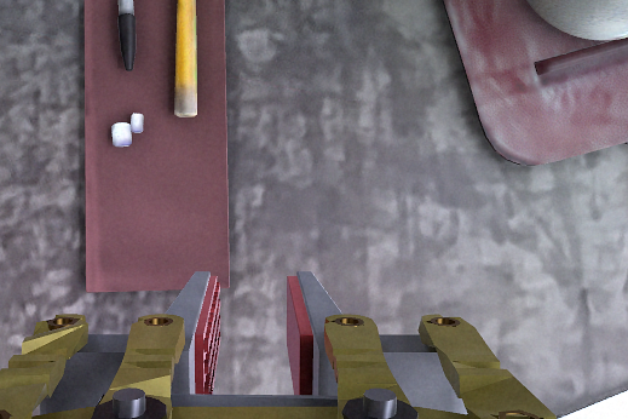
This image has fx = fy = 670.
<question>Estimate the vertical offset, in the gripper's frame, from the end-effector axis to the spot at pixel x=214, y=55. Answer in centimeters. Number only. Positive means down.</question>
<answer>-8.7</answer>
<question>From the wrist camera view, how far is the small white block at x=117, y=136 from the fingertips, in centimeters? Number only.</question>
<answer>14.7</answer>
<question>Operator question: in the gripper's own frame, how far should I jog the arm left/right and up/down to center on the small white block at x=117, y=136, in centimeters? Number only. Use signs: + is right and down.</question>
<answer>[-6.4, -4.8]</answer>
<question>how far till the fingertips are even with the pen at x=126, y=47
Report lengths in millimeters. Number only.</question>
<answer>130</answer>
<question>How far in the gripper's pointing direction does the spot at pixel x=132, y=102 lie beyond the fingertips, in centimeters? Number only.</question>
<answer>13.2</answer>
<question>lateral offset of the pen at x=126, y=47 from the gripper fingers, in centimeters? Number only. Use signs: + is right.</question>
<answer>-6.0</answer>
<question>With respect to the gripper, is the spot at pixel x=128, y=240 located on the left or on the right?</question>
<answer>left</answer>
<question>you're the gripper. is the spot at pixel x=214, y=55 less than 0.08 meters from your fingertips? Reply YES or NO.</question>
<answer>NO</answer>
